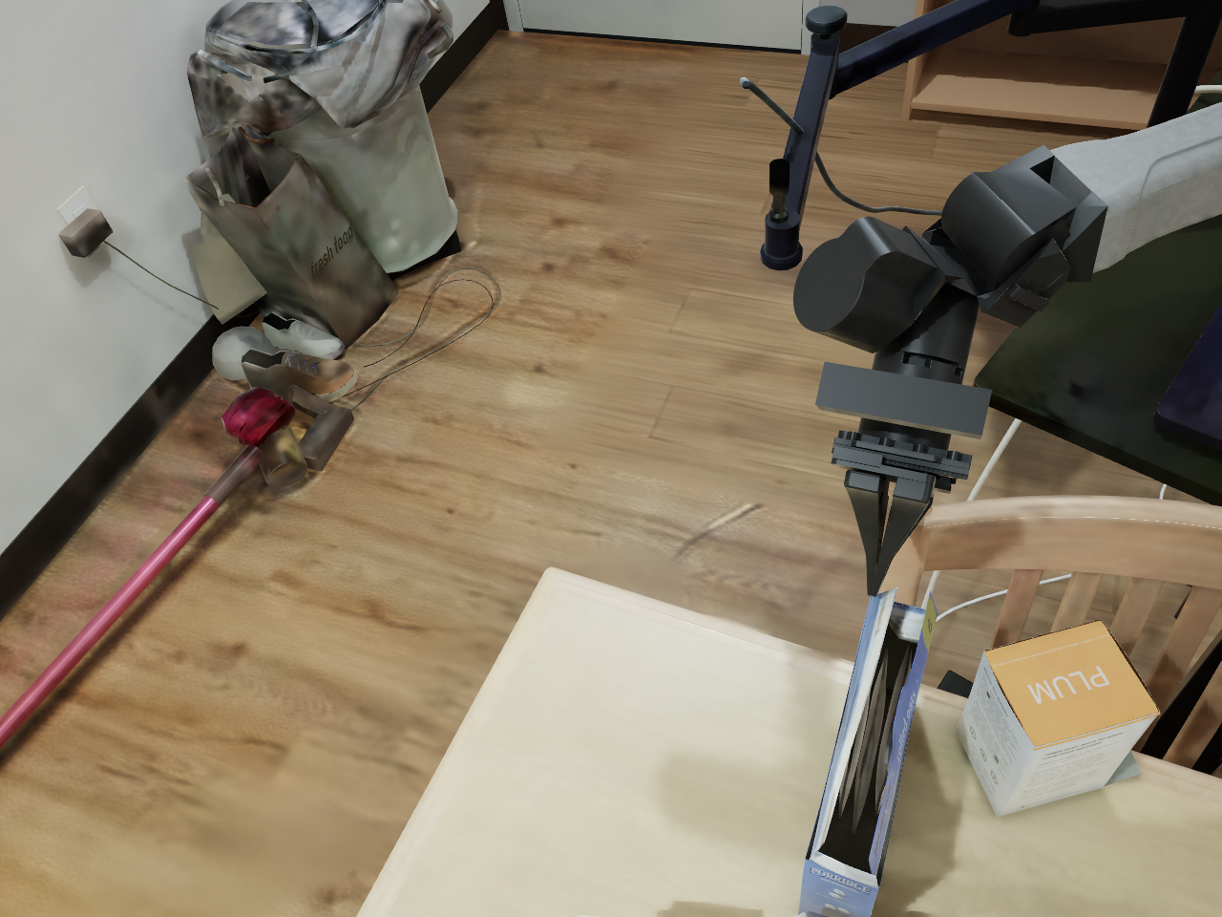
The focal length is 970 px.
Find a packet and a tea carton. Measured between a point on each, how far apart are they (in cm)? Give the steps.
Packet: at (878, 693), depth ≈ 67.2 cm
Tea carton: at (1058, 714), depth ≈ 62.6 cm
Gap across the image ≈ 10.3 cm
Depth gap = 67.2 − 62.6 = 4.6 cm
Total distance = √(gap across the image² + depth gap²) = √(10.3² + 4.6²) = 11.3 cm
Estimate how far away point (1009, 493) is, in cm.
179.2
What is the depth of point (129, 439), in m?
2.083
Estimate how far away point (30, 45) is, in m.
1.699
